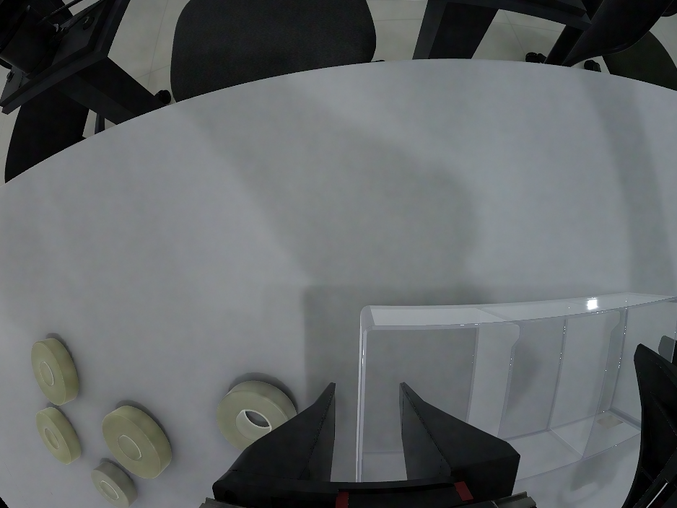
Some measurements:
does the gripper need to shift left to line up with the small pale ring at <118, 477>
Return a boolean.
true
How far away is the yellow disc at <129, 426> from the hand's fingertips? Reply in plain English.
The fingertips are 17.4 cm from the yellow disc at <129, 426>.
How far vertically does the small pale ring at <118, 477> sit from the gripper's forward line, in the gripper's own frame? Reply in plain English.
Looks like 12.4 cm down.
After a 1 cm push forward along its pointing axis, is the end effector still shy of the spot at <395, 283>? Return a boolean.
true
What translation of the gripper, in its own frame, lands the fingertips on the spot at <497, 136>? Reply in plain English.
8.7 cm right, 15.4 cm up and 2.3 cm forward.
The spot at <229, 224>: does the gripper go up or down in its camera picture to point straight at it? Reply in plain English.
It has to go up to point at the spot at <229, 224>.
Left of the end effector or right of it, where's the spot at <229, 224>? Reply in plain English.
Left, no doubt.
